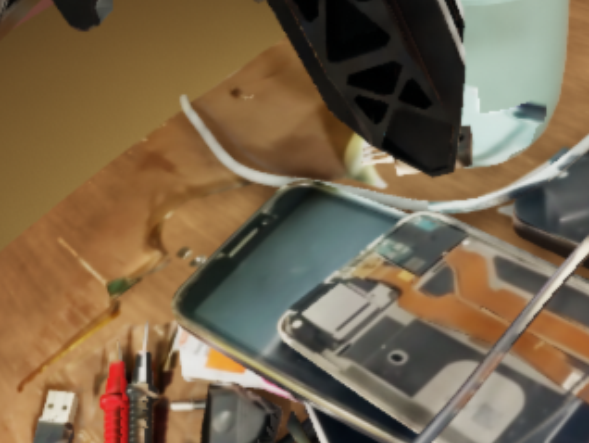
Operator: I'd like to know which is nearer the camera: point x=125, y=354 or point x=332, y=56.
Robot: point x=332, y=56
Operator: Out of point x=289, y=52 and point x=184, y=440, which is closer in?
Robot: point x=184, y=440
Operator: does point x=186, y=32 exceed 100 centimetres in distance from the camera
Answer yes or no.
Robot: yes
Operator: What's the z-distance of point x=484, y=165 from the camera? Roughly is fine. Spell it out.
Robot: twenty-eight centimetres
Operator: From the camera, how far is point x=275, y=347? Roughly is fine. Spell it out.
Robot: twenty-two centimetres
